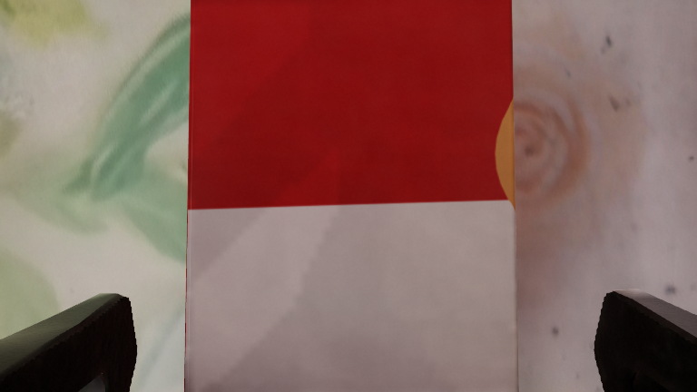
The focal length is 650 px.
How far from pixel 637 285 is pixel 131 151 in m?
0.15

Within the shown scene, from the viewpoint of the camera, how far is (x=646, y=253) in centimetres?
18.8

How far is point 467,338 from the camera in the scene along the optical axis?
0.280 feet

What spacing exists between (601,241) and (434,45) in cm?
12.2

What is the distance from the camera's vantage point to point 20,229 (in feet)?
0.62

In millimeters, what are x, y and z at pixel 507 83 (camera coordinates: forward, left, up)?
(88, -21, 15)

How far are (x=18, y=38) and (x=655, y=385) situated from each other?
18.6 centimetres

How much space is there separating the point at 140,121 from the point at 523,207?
114 millimetres

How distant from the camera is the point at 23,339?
0.08 m

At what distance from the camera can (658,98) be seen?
0.19 m

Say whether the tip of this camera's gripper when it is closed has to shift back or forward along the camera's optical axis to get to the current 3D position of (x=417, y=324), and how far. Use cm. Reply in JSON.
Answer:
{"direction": "back", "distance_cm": 2.0}

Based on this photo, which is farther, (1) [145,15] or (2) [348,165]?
(1) [145,15]

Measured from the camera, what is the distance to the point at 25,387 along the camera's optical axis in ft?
0.23

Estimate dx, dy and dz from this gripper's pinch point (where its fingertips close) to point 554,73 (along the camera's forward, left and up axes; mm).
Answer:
(86, -57, 57)

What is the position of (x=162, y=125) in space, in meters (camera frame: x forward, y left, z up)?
(0.190, 0.054, 0.020)

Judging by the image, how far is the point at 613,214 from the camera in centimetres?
18.9

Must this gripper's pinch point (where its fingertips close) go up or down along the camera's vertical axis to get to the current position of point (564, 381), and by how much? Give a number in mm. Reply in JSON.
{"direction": "down", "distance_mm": 32}

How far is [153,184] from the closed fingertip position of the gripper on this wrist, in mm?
105

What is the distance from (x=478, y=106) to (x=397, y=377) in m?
0.04

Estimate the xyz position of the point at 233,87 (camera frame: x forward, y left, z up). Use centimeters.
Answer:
(8.7, 1.5, 1.4)

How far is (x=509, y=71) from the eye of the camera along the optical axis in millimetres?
88

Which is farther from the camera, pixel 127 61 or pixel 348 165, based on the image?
pixel 127 61

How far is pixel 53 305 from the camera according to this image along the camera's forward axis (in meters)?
0.19

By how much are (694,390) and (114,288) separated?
0.15m

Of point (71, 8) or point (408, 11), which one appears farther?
point (71, 8)
